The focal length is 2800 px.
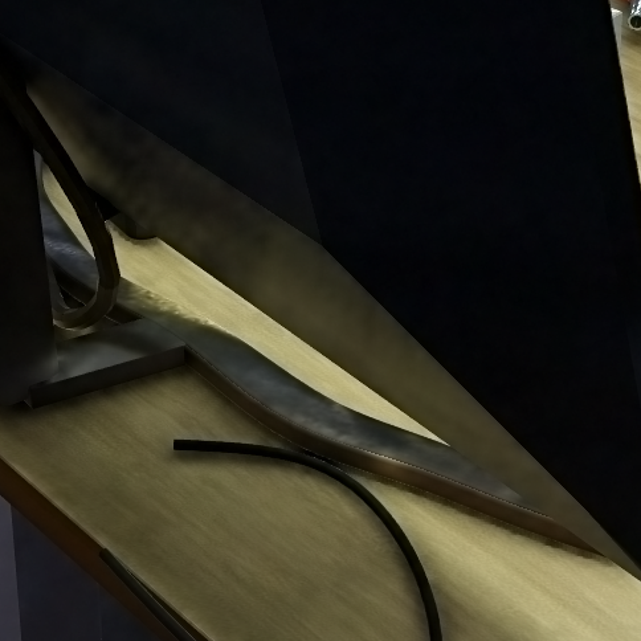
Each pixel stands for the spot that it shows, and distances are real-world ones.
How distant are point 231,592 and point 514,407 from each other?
0.183 m

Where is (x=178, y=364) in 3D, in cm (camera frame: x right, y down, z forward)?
(-5.9, 1.8, 115.7)

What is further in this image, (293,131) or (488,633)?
(488,633)

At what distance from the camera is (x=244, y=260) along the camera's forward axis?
101.2cm

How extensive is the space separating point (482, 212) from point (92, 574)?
0.979 feet

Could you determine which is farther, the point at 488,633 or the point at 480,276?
the point at 488,633

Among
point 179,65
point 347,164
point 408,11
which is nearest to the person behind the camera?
point 408,11

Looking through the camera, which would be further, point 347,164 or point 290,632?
point 290,632

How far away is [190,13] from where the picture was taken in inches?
34.79

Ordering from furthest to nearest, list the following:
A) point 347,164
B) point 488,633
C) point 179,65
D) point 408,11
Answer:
point 488,633, point 179,65, point 347,164, point 408,11

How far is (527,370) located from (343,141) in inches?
3.57

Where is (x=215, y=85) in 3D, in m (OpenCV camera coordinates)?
(-0.034, -0.075, 0.895)

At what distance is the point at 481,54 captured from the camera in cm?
78.9

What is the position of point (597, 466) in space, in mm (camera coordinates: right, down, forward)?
(86, 45, 866)

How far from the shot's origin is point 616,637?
0.987 m

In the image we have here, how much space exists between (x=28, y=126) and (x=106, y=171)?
0.038 m

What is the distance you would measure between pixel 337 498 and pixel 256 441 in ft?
0.175

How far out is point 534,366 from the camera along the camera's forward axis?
0.857 m

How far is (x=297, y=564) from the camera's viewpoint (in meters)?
1.031

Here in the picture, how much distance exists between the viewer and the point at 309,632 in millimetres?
993

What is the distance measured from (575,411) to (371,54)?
12.9 centimetres

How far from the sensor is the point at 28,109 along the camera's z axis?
1.074 metres

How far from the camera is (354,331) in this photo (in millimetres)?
955
